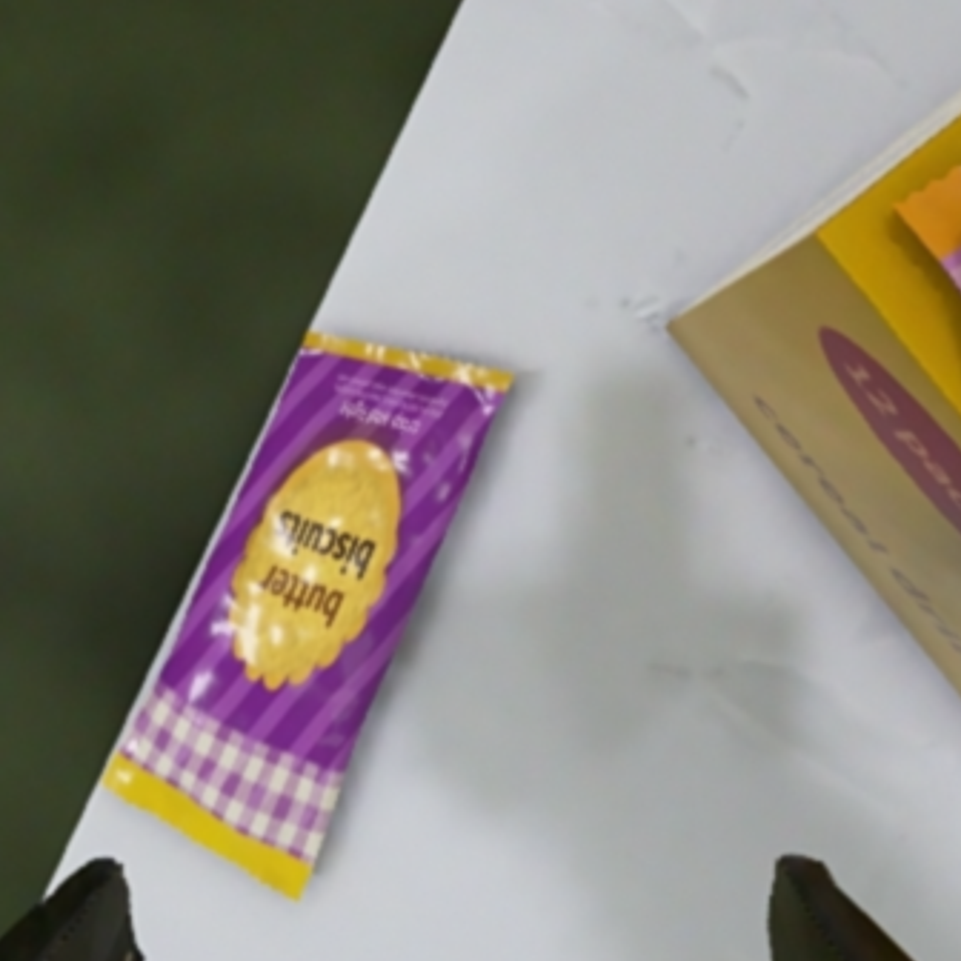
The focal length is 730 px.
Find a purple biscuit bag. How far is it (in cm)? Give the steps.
Position in the image: (287, 610)
Opposite edges: (199, 843), (401, 349)
Size in pixels = sqrt((401 - 199)^2 + (843 - 349)^2) = 534 px
Actual size ≈ 18.3 cm
Depth = focal length * actual size / size in pixels = 730 * 18.3 / 534 = 25.0 cm
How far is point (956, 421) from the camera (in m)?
0.14
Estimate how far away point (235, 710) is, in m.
0.24
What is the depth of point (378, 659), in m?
0.25
